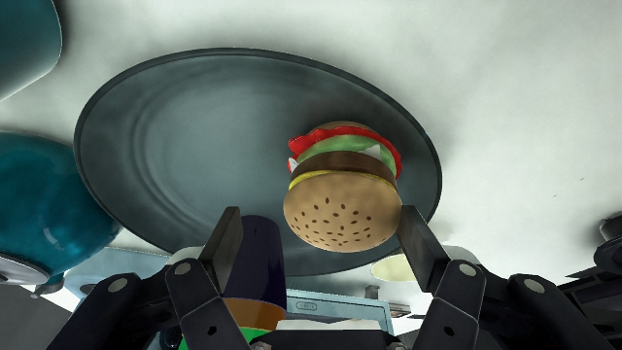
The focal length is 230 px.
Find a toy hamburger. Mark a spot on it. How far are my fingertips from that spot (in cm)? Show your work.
Where the fingertips would meet: at (319, 206), depth ≈ 13.9 cm
Toy hamburger: at (329, 169), depth ≈ 11.9 cm
Forward = object depth - fingertip depth = 11.9 - 13.9 = -2.0 cm
Right of the fingertips ≈ 0.5 cm
Down from the fingertips ≈ -2.2 cm
Distance = √(forward² + right² + down²) = √((-2.0)² + 0.5² + (-2.2)²) = 3.0 cm
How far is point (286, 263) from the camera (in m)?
0.277
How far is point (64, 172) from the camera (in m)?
0.166
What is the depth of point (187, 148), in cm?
17.0
